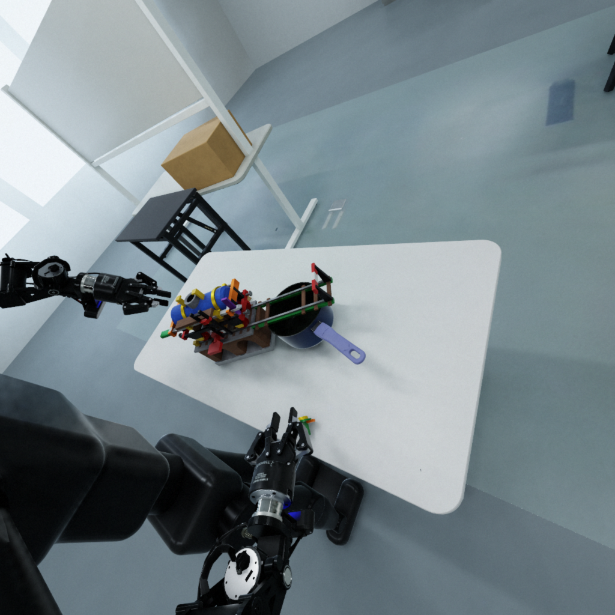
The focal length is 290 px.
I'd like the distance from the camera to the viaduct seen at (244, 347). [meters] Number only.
0.87
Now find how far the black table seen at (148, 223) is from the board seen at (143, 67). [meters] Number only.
0.86
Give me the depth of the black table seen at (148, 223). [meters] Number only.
1.88
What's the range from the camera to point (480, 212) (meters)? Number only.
1.68
